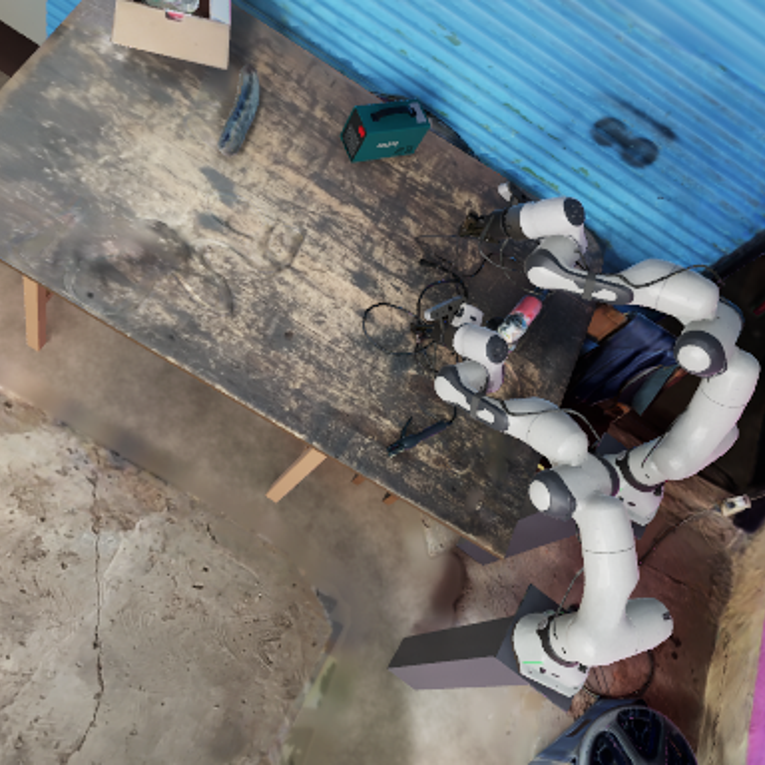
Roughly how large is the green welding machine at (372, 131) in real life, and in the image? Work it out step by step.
True size ≈ 27.6 cm
Opposite edges: (341, 136), (430, 123)
Size in pixels = √((430 − 341)² + (136 − 123)²) = 90 px
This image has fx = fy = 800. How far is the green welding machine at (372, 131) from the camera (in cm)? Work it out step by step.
Distance from the camera = focal length × true size ÷ size in pixels = 800 × 27.6 ÷ 90 = 245.3 cm
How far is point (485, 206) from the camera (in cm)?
260.0
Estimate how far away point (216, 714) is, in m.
2.65
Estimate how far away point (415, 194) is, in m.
2.53
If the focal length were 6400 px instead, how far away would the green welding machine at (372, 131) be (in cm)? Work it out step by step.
Distance from the camera = focal length × true size ÷ size in pixels = 6400 × 27.6 ÷ 90 = 1962.7 cm
